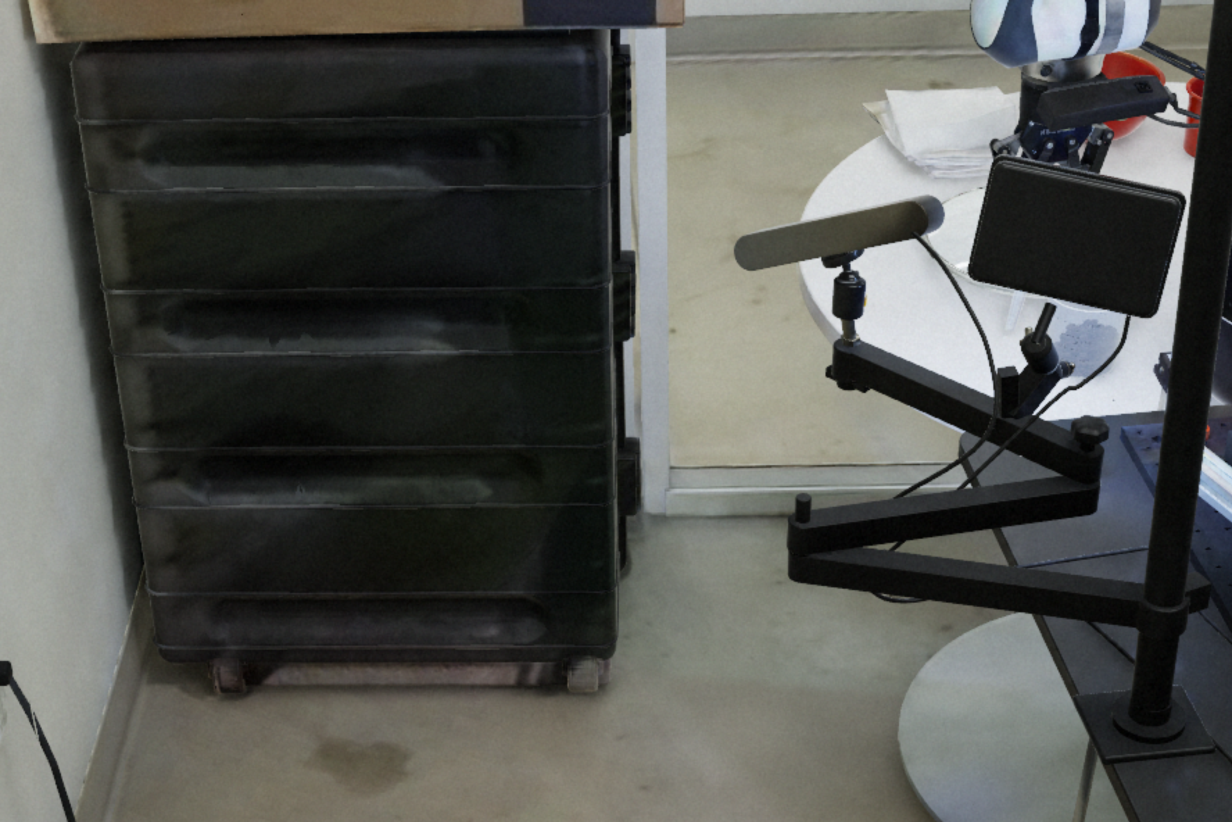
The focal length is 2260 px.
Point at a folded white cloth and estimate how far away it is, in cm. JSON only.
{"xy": [959, 113], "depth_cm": 270.5}
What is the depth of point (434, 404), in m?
2.809
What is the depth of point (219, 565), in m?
2.944
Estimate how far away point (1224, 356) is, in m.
2.184
